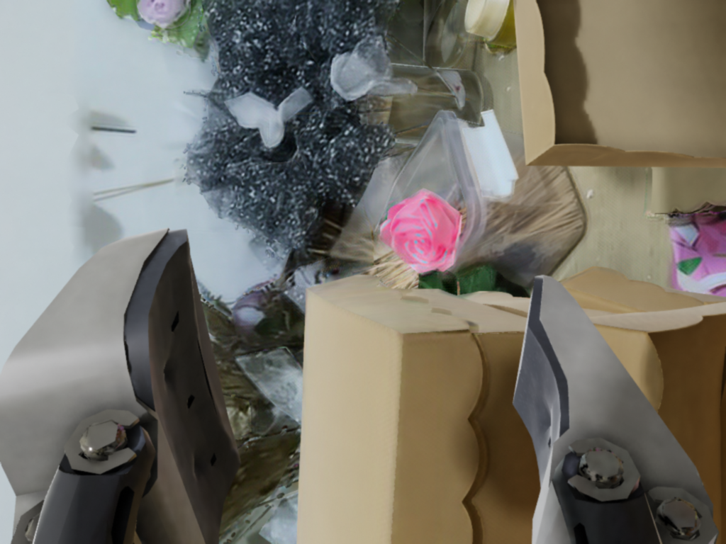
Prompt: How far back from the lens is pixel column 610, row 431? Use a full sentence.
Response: Pixel column 610, row 431 has a depth from the camera of 9.4 centimetres.

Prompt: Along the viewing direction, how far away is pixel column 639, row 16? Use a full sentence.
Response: The distance from the camera to pixel column 639, row 16 is 29.6 centimetres.

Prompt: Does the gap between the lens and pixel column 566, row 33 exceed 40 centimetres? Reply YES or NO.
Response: NO

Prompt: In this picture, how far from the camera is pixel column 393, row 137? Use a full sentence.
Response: Relative to the camera, pixel column 393, row 137 sits at a depth of 62.2 centimetres.

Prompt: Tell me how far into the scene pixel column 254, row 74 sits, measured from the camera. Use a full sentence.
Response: The camera sees pixel column 254, row 74 at a depth of 64.6 centimetres.

